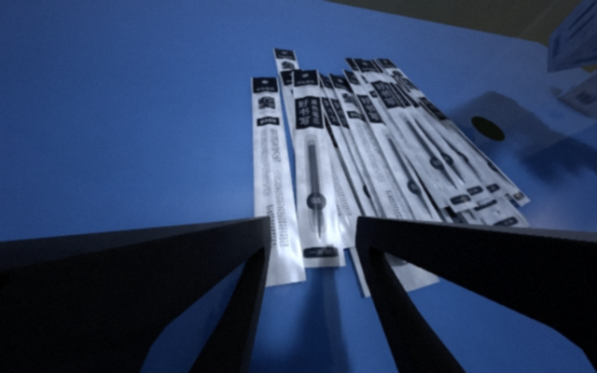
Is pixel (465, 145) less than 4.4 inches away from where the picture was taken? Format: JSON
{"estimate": false}
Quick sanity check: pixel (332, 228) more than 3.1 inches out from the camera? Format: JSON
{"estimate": true}
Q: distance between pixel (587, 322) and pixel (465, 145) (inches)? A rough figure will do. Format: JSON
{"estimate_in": 8}
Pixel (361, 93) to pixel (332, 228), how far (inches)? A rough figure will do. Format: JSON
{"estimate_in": 5}
